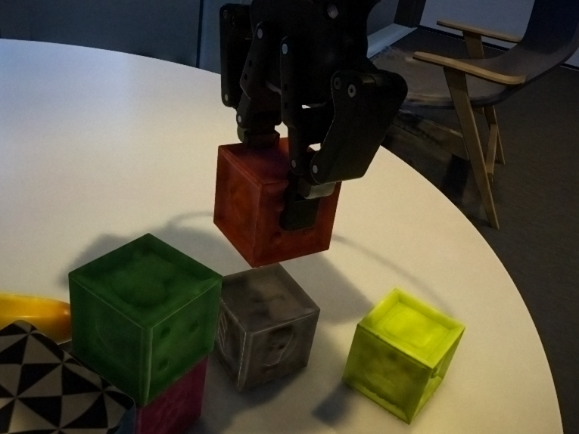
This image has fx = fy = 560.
Q1. From the camera, how far is the lime green block at (x=386, y=347)?
A1. 13.9 inches

Q2. Tell me how far into the scene the armchair at (x=493, y=75) sits, measured from the camera.
A2. 74.7 inches

Q3. Give the depth of the spot at pixel (x=468, y=132) relative to the camera.
A3. 79.0 inches

Q4. What depth does the camera see the spot at pixel (x=410, y=397) at?
A4. 14.1 inches

